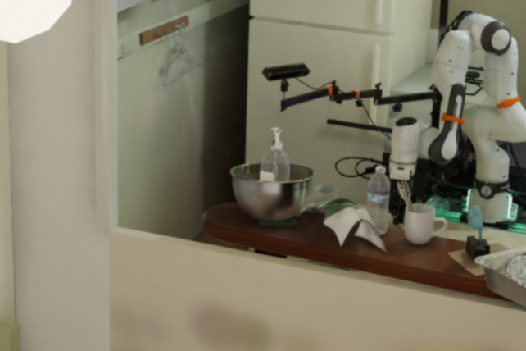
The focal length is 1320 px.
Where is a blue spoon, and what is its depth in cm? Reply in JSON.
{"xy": [472, 220], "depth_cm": 366.0}
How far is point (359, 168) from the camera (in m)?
6.197
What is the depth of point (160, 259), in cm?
390.2
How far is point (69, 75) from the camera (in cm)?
382.9
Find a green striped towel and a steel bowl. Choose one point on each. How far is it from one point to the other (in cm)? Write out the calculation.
Green striped towel: pixel (340, 221), depth ~ 377.7 cm
Steel bowl: pixel (267, 201), depth ~ 383.3 cm
Offset across the image ~ 21.8 cm
Depth offset = 383.3 - 377.7 = 5.6 cm
Straight-line distance = sqrt(offset across the image**2 + depth offset**2) = sqrt(21.8**2 + 5.6**2) = 22.5 cm
